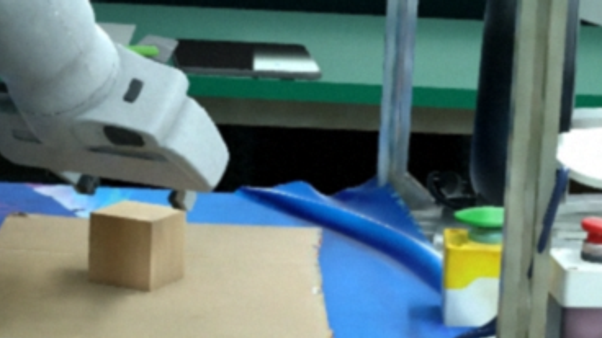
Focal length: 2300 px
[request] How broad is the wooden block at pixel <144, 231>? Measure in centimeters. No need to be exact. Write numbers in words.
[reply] Eight centimetres
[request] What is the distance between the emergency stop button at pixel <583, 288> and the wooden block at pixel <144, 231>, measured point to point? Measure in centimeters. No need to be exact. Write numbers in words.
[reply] Thirty-six centimetres
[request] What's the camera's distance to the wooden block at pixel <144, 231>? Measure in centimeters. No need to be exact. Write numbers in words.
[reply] One hundred eighty-eight centimetres
